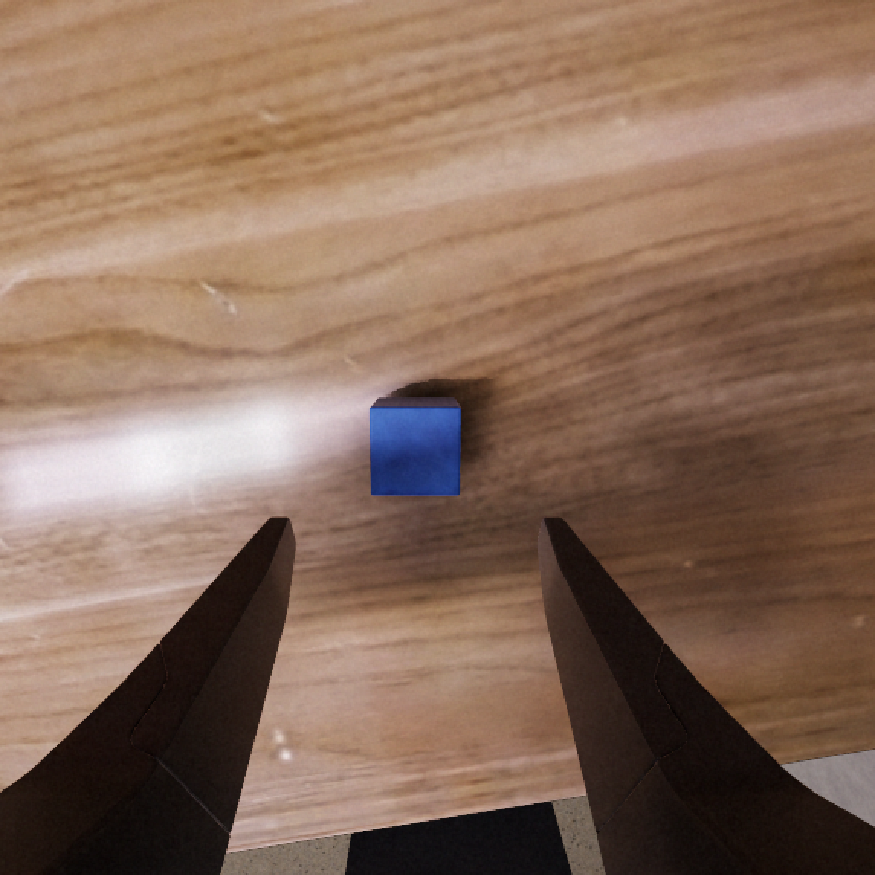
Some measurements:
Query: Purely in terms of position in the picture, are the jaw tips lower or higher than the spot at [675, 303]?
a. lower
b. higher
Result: a. lower
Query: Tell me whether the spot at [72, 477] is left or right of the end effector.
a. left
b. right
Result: a. left
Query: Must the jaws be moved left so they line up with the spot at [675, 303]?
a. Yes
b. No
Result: b. No
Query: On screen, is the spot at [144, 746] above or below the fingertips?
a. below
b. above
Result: a. below
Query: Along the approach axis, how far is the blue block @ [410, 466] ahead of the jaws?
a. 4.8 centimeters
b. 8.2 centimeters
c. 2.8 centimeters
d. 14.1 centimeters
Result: c. 2.8 centimeters
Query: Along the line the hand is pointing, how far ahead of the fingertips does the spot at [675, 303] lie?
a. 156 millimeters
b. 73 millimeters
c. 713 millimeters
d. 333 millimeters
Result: b. 73 millimeters
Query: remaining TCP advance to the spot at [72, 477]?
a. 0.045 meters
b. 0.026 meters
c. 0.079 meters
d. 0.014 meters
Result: a. 0.045 meters
